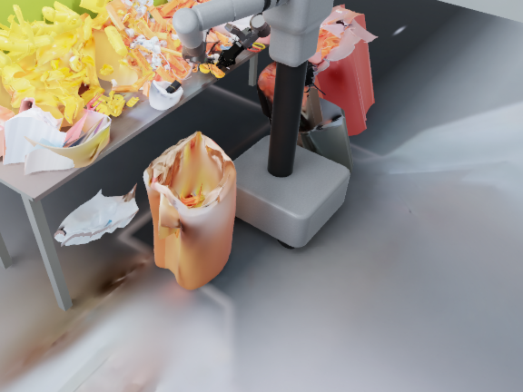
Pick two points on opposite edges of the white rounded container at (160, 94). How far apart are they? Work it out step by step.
Real size ≈ 12.7 cm
Edge pixels: (149, 94), (180, 96)
Size in pixels = √((180 − 149)² + (96 − 94)²) = 31 px
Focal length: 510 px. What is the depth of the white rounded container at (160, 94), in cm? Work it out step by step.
Depth = focal length × real size ÷ size in pixels = 510 × 12.7 ÷ 31 = 208.9 cm
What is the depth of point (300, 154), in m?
2.610
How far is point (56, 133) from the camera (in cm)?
172.9
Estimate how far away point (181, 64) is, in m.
2.232
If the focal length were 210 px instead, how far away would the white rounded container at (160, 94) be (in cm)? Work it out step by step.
Depth = focal length × real size ÷ size in pixels = 210 × 12.7 ÷ 31 = 86.0 cm
